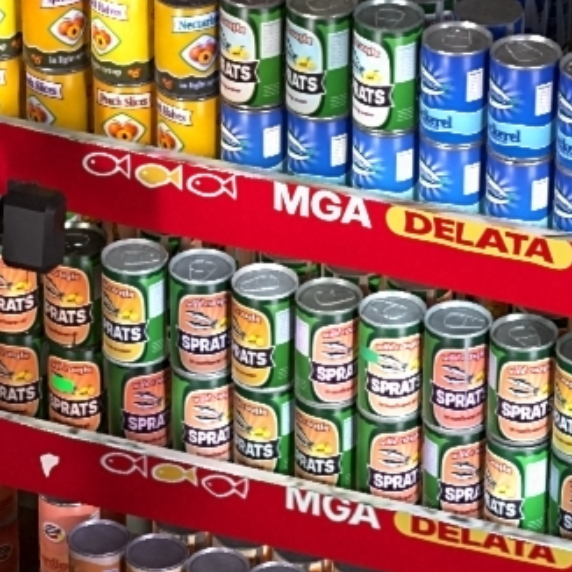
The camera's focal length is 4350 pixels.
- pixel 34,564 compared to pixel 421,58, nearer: pixel 421,58
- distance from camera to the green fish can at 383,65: 11 feet
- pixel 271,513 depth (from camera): 11 feet
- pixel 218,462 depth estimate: 11 feet
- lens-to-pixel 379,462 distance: 11 feet
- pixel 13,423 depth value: 12 feet
